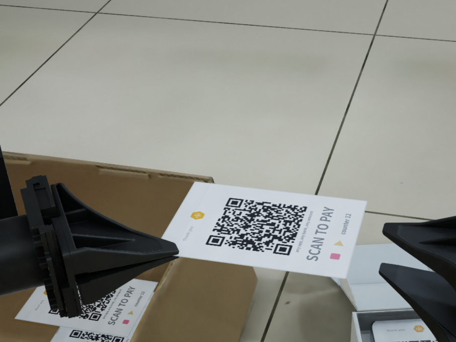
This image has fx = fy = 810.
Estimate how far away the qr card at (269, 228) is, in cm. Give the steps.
Real span ≈ 14.9 cm
Edges: (174, 215), (356, 240)
Span in the image = √((356 - 174)² + (240 - 215)²) = 184 px
Depth = focal length · real span / span in the image = 810 · 14.9 / 184 = 65.6 cm
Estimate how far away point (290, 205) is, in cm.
66.3
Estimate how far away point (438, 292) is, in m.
0.61
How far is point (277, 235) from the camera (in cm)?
63.0
